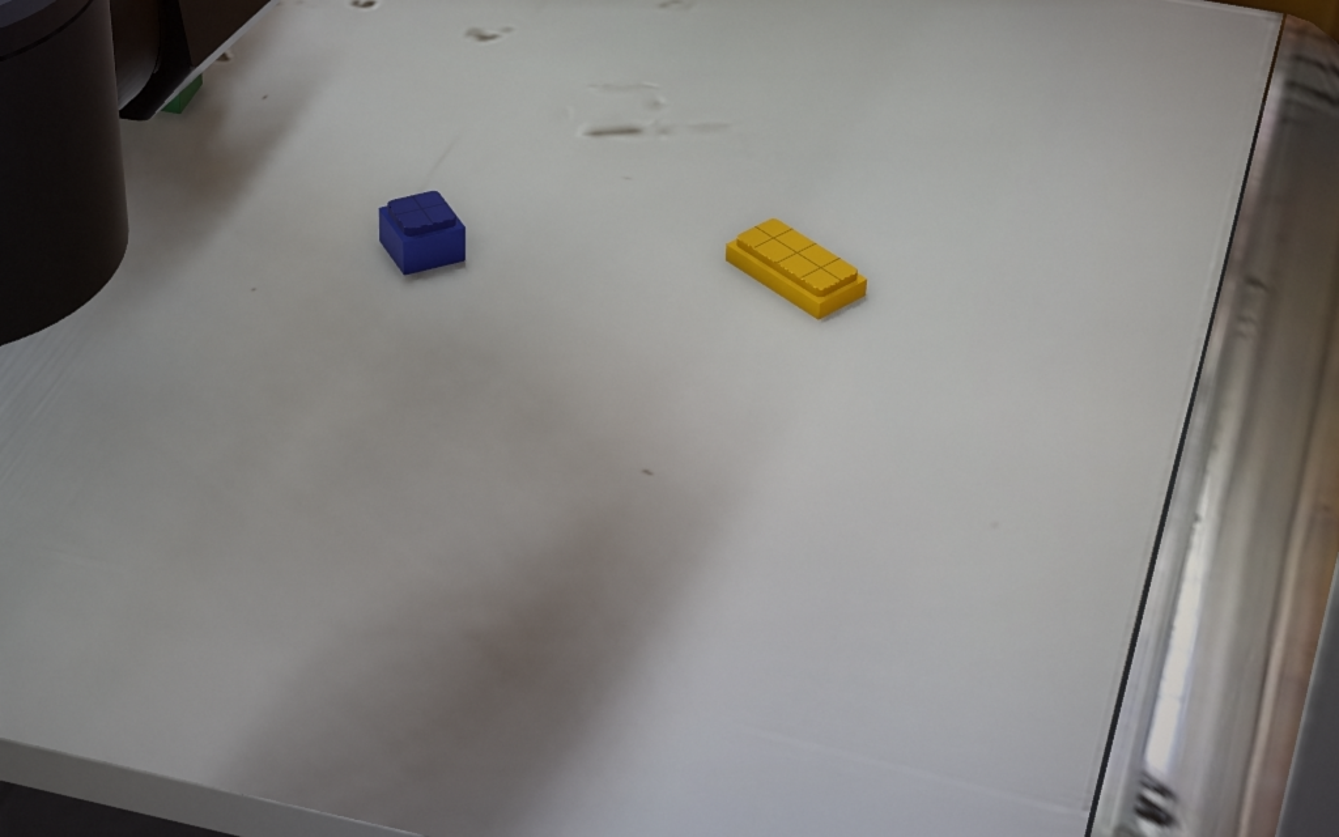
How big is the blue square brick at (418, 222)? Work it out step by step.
Actual size ≈ 3.7 cm
Edges: (412, 194), (430, 269)
Size in the image = √((430 - 412)² + (269 - 194)²) = 77 px
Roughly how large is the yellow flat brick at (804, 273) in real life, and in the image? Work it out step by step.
Actual size ≈ 6.4 cm
Edges: (741, 232), (851, 303)
Size in the image = √((851 - 741)² + (303 - 232)²) = 131 px
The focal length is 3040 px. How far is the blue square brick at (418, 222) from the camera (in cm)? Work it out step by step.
Depth = focal length × actual size / size in the image = 3040 × 3.7 / 77 = 146.1 cm
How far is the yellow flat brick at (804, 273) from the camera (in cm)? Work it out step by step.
Depth = focal length × actual size / size in the image = 3040 × 6.4 / 131 = 148.5 cm
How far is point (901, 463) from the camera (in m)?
1.329
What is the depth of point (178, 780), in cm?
115.8
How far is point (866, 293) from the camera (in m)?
1.431
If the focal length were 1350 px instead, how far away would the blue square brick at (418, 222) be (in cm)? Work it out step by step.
Depth = focal length × actual size / size in the image = 1350 × 3.7 / 77 = 64.9 cm
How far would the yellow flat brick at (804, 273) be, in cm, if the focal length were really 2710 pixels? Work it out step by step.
Depth = focal length × actual size / size in the image = 2710 × 6.4 / 131 = 132.4 cm
